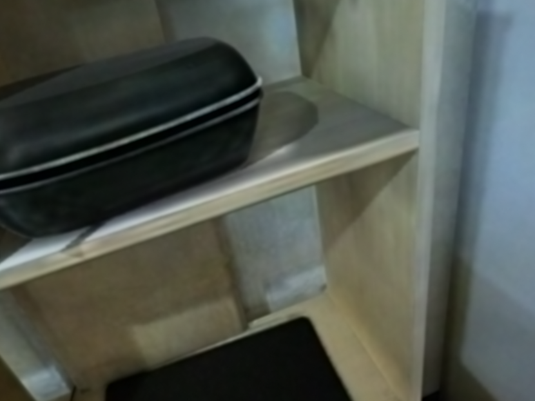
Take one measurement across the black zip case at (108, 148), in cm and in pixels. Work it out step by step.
True size ~ 13.3 cm
Edges: (79, 64), (130, 210)
Size in the image = sqrt((130 - 79)**2 + (210 - 64)**2) = 155 px
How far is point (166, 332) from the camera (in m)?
0.65
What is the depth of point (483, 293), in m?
0.82
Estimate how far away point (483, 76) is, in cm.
65.3
